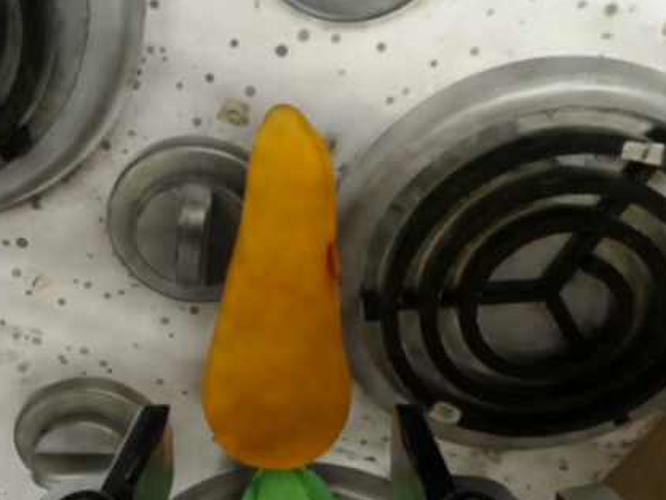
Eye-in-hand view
how do i move the hand so it points straight at the orange carrot located at x=275, y=302, left/right and up/down Answer: Left: 0.2 cm / up: 3.1 cm.
lateral offset of pixel x=564, y=72 from the gripper fingers? Answer: Right: 7.3 cm.
According to the camera on the gripper, do we move up or down to point at pixel x=564, y=72? Answer: Up.
how much further forward from the fingertips to the orange carrot located at x=275, y=302 Answer: About 0.5 cm.
Estimate the camera's range to pixel x=564, y=72. Answer: About 15.9 cm.
